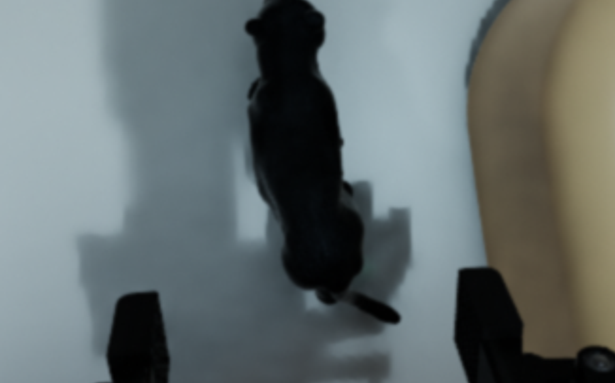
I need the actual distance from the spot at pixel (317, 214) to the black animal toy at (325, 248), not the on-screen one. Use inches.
0.4 inches
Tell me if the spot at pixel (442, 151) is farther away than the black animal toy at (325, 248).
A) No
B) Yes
B
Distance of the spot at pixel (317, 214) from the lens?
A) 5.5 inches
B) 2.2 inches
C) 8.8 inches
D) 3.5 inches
C
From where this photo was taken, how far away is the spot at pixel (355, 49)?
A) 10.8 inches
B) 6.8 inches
A
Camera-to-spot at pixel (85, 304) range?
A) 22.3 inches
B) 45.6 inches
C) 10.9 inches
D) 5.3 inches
C
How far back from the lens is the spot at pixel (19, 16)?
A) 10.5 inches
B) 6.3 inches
A
